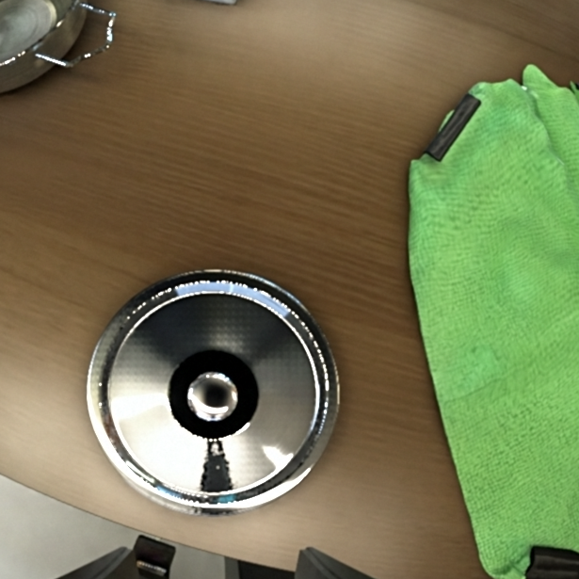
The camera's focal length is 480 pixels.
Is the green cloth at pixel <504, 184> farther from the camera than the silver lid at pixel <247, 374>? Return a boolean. True
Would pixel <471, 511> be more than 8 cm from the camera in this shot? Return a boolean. True
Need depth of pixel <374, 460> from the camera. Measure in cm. Roughly 18.9 cm
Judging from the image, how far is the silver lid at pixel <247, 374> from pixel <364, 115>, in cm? Roughly 12.7 cm
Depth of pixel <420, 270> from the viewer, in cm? Roughly 19.9 cm
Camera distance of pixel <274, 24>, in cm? Roughly 21.3 cm
